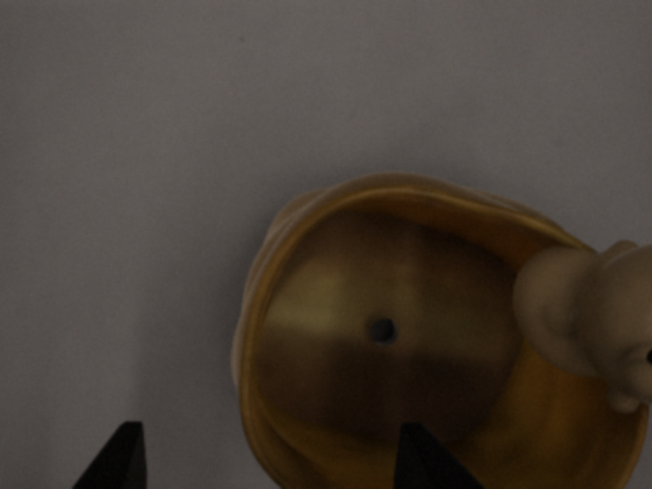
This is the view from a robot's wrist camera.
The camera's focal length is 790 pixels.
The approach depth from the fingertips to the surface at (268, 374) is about three inches.
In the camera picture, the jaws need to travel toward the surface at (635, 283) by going up.
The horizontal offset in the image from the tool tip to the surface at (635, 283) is two inches right.
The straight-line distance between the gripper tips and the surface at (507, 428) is four inches.
